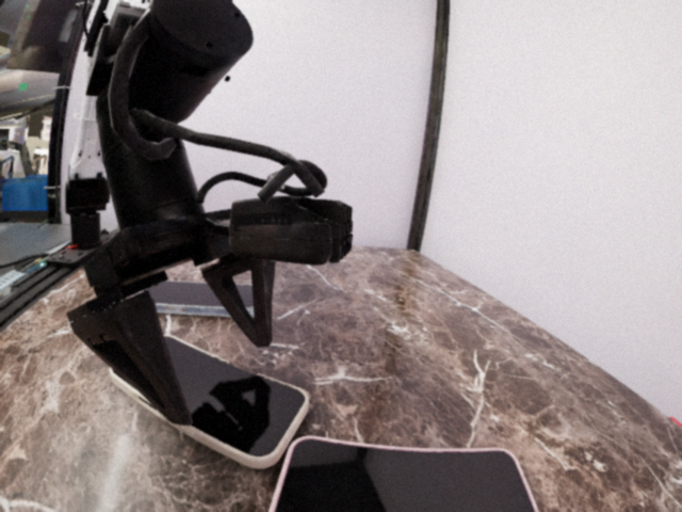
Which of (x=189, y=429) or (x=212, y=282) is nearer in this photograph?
(x=189, y=429)

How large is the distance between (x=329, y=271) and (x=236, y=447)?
0.38m

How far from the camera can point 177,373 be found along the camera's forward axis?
18.6cm

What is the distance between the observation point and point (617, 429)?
0.15 meters

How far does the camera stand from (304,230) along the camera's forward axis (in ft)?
0.38

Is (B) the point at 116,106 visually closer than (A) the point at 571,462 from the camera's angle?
Yes

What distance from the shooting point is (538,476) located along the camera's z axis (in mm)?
131

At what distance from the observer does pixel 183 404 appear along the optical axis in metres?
0.12

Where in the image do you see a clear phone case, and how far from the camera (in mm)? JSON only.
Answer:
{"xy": [203, 310], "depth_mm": 291}

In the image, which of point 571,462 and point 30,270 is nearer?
point 571,462

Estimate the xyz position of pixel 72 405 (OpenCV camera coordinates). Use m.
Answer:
(-0.194, 0.108, 0.129)

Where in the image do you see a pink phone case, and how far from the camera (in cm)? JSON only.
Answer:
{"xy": [290, 449], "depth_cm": 14.5}

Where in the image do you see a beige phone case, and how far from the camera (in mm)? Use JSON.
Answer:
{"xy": [198, 435], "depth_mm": 140}

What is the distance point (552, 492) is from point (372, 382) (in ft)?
0.58

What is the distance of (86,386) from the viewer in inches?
5.96

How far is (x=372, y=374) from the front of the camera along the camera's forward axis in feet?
0.81

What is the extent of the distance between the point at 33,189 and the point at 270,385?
2.985 feet

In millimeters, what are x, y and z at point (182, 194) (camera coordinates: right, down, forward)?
(-89, -35, 147)

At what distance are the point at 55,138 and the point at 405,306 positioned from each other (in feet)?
2.94

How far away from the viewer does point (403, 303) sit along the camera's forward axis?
414 millimetres
